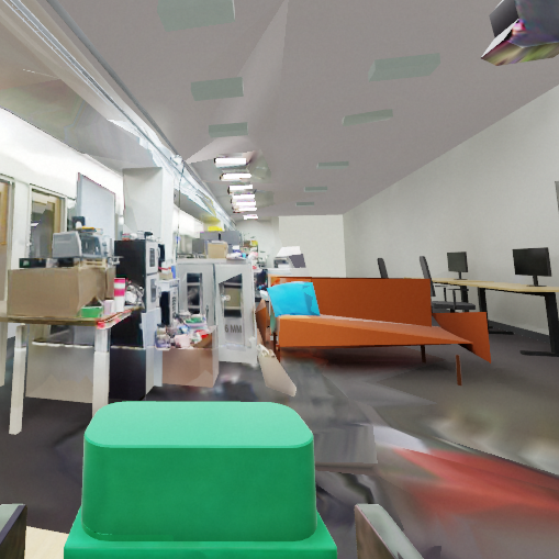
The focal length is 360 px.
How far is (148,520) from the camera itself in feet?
0.29

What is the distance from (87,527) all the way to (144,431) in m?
0.02

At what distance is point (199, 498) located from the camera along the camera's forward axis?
0.301 ft

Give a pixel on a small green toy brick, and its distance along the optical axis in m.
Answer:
(248, 552), 0.095 m

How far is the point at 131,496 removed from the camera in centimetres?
8.6

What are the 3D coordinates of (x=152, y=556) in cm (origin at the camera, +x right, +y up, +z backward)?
(-3.6, -6.0, -8.7)

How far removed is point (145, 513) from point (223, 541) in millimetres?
19

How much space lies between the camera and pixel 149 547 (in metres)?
0.09

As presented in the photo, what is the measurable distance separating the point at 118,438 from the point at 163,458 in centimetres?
1.2

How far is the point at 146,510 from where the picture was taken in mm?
88

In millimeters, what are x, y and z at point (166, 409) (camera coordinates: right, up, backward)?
(-42, -36, -108)

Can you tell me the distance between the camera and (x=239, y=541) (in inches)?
3.75

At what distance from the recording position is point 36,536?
0.967 ft

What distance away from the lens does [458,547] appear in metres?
1.75
